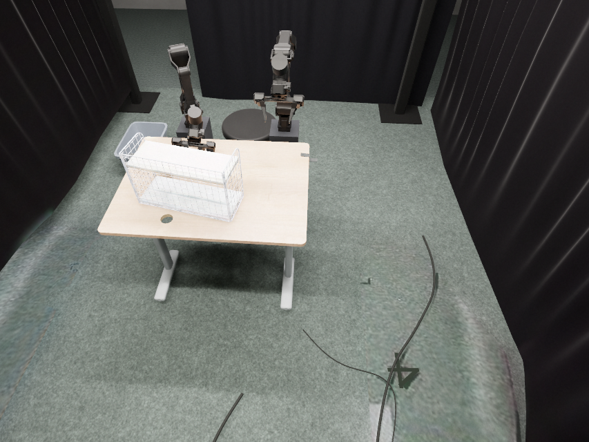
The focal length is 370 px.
With the wire rack at 192,204 as zero, what's the depth of the point at 523,204? Round it. Answer: ~0.3 meters
Estimate depth: the point at 72,179. Round it. Answer: ~2.3 meters
Need the camera-distance difference: the point at 65,281 minus the point at 553,353. Round it. Answer: ~0.4 meters
Would you say the point at 349,55 is behind the point at 360,210, depth-wise, from the camera's view? Write 1 for yes and 0 for no. Answer: 1
